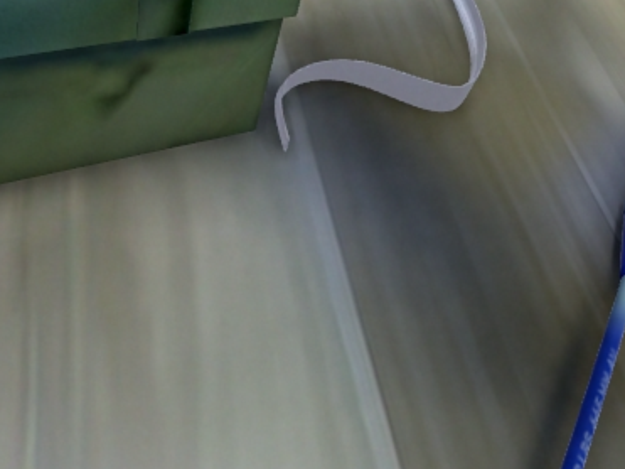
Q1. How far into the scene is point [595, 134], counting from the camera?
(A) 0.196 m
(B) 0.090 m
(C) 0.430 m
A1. C

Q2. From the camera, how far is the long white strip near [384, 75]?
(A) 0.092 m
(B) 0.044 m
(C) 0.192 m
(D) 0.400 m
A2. D

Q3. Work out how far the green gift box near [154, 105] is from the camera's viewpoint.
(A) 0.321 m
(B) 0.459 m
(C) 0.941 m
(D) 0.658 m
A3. A

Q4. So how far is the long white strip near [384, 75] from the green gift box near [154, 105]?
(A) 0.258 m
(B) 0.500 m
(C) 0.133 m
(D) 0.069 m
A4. C

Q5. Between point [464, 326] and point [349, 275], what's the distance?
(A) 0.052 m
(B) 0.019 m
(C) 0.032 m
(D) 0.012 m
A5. A

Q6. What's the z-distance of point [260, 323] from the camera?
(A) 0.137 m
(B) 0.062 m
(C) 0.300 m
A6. C

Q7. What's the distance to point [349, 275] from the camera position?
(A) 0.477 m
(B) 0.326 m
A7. B

